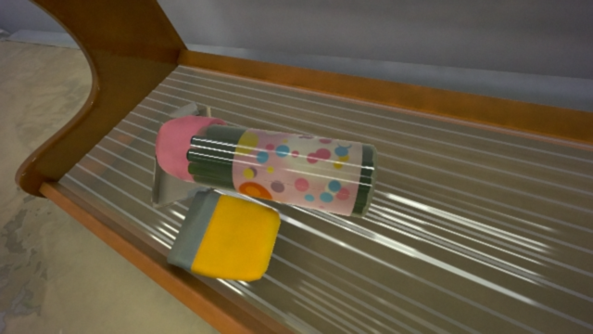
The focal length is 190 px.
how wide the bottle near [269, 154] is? about 36mm
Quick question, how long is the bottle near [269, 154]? about 92mm
